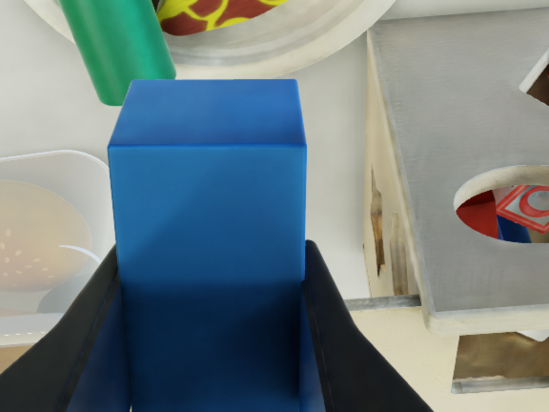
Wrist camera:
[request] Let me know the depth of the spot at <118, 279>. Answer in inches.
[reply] ~5.5 in
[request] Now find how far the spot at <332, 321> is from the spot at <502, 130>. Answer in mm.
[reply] ~178 mm
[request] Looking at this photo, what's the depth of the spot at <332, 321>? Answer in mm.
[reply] ~127 mm
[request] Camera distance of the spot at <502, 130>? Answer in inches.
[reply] ~11.3 in
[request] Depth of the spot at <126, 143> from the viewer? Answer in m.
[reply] ~0.128 m
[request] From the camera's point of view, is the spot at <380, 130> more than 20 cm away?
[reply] yes
